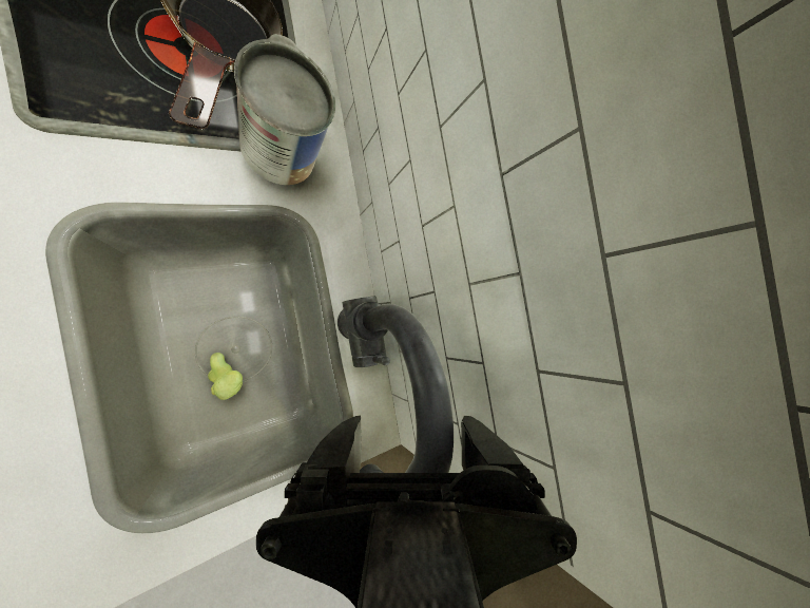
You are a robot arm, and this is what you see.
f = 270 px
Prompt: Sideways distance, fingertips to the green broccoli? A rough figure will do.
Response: 17 centimeters left.

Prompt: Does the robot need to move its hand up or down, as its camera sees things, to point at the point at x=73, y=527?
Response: Down.

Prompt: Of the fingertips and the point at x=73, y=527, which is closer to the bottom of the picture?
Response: The point at x=73, y=527.

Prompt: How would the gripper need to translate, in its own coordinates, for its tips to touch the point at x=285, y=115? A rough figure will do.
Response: 9 centimeters left, 21 centimeters up and 5 centimeters forward.

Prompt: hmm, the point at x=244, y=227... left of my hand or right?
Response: Left.

